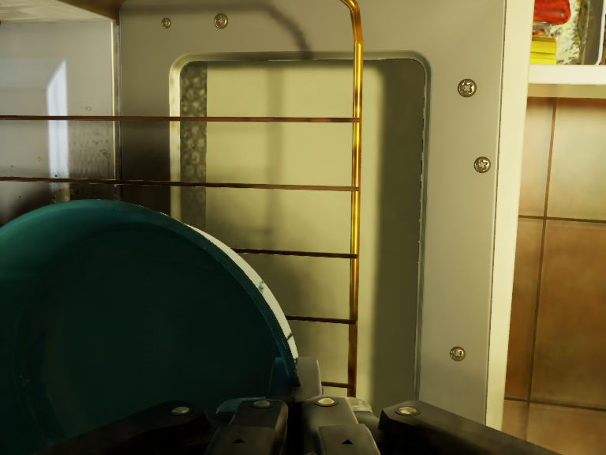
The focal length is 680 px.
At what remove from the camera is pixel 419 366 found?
34.4cm

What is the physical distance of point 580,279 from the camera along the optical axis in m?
1.275

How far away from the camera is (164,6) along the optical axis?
1.141 ft

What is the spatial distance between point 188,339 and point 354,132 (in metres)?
0.103

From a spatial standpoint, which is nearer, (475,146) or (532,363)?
(475,146)

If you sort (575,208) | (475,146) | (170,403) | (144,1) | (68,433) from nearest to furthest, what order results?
(170,403) → (68,433) → (475,146) → (144,1) → (575,208)

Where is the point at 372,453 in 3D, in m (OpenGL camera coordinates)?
(0.013, -0.041, -0.125)

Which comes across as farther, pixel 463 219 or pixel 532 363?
pixel 532 363

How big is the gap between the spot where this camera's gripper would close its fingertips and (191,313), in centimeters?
4.4

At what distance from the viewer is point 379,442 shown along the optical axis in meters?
0.151

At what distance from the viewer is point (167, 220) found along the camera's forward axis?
0.593 feet

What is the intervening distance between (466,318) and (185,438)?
0.213 meters

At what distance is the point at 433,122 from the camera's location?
328 millimetres

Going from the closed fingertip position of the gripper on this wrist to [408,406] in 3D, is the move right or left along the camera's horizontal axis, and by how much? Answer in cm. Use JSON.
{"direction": "right", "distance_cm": 2.6}

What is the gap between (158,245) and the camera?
22.0 centimetres

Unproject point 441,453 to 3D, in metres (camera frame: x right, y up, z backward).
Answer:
(0.029, -0.047, -0.142)

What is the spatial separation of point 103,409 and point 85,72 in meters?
0.201

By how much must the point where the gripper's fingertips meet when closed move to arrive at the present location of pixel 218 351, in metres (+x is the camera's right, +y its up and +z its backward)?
(-0.026, 0.008, -0.017)

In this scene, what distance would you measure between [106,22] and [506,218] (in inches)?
9.68

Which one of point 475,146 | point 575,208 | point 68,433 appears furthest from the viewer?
point 575,208

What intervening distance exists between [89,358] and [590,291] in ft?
3.957

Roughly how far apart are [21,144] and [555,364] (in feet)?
3.813

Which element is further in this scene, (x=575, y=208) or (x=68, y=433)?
(x=575, y=208)

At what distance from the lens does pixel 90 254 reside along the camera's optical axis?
0.740ft

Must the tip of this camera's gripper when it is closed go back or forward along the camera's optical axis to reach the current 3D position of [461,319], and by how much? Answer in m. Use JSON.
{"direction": "forward", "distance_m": 0.129}

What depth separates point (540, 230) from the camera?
1.280 metres

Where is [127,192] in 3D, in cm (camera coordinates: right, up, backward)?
(-9.4, 1.9, -36.4)
